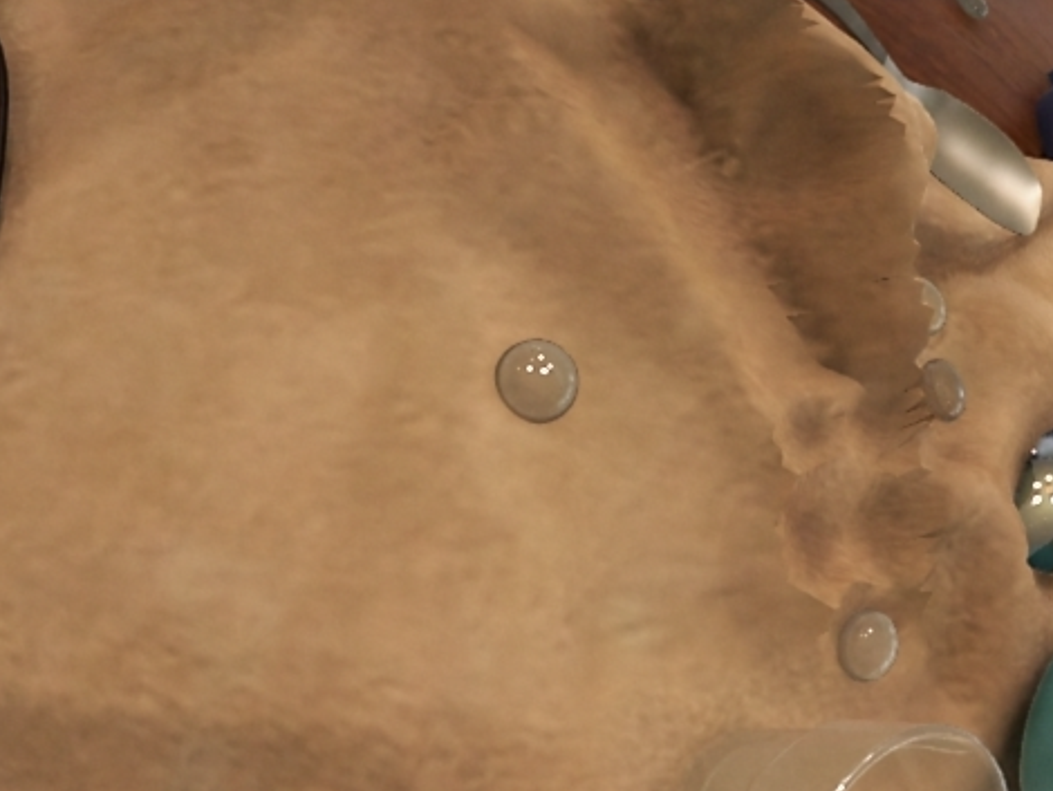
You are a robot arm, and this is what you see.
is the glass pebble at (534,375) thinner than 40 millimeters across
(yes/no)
yes
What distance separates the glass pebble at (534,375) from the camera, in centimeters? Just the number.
14.2
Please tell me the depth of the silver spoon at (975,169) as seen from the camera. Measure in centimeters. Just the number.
18.1
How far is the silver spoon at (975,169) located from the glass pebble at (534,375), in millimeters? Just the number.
176
